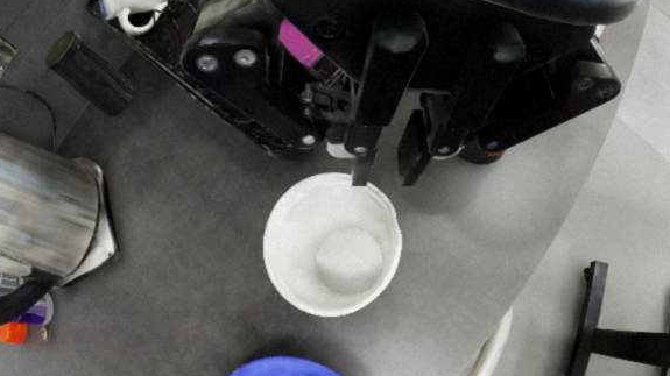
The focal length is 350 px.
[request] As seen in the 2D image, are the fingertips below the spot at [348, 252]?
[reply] nope
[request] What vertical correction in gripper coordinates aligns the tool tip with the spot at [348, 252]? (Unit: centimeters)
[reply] 1.8 cm down
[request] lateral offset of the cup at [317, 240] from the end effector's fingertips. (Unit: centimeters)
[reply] 3.3 cm left
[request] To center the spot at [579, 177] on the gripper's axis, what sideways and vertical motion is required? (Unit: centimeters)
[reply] 22.0 cm right, 4.6 cm up
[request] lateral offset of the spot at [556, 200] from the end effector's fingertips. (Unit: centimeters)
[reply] 18.8 cm right
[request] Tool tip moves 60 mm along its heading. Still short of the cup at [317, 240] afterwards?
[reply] yep
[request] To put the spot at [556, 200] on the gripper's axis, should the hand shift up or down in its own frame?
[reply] up
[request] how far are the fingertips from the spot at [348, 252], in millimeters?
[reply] 117 mm
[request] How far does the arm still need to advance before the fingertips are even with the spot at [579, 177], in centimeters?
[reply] 9.5 cm
